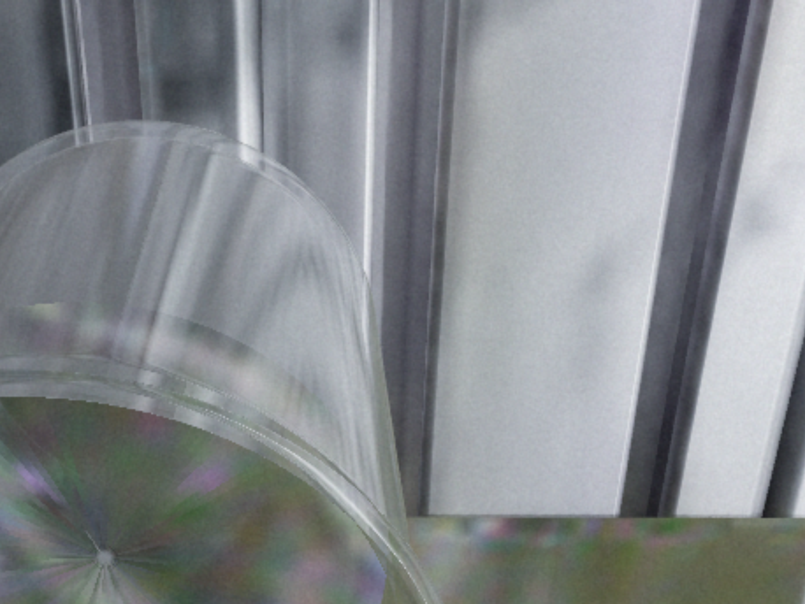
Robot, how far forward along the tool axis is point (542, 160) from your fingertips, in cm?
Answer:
6.3 cm.
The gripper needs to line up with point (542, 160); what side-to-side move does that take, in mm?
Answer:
I'd say 43 mm to the right.
